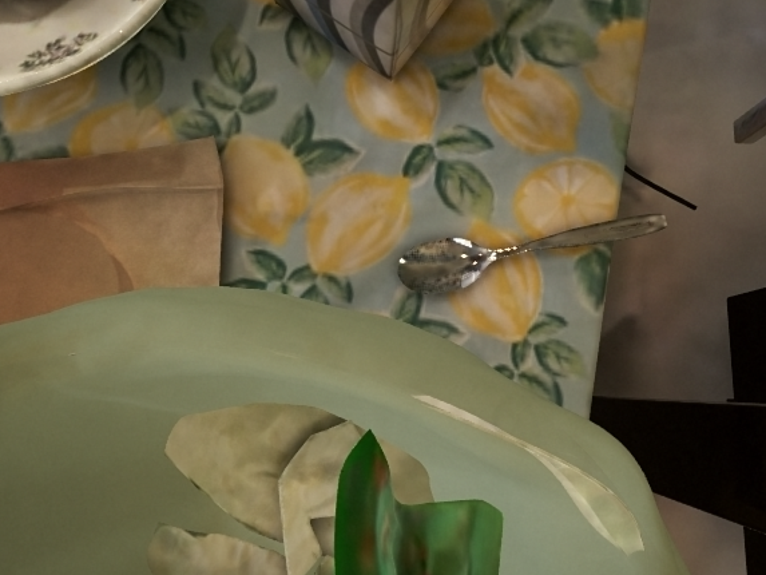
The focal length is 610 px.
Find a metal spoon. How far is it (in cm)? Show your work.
Location: (440, 269)
Opposite edges: (398, 274), (665, 221)
Size in the image = √((665 - 398)² + (274 - 221)²) = 272 px
Real size ≈ 20.8 cm
Distance = focal length × real size / size in the image = 610 × 20.8 / 272 = 46.6 cm
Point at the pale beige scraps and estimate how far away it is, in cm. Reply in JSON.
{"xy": [280, 470], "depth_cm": 37.3}
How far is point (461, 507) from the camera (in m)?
0.174
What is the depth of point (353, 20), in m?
0.421
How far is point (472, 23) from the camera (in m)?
0.476
